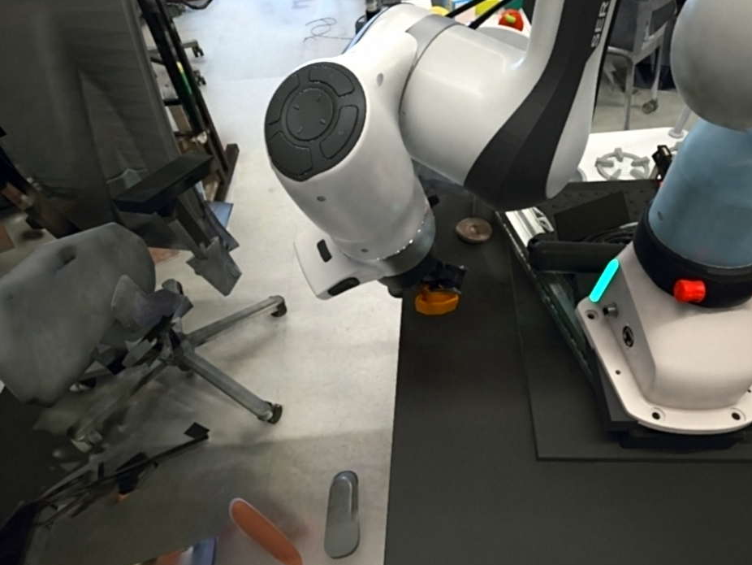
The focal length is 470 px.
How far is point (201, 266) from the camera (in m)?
0.989
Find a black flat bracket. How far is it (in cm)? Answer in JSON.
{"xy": [568, 232], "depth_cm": 69.0}
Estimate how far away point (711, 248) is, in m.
0.412
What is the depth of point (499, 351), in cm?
62.4
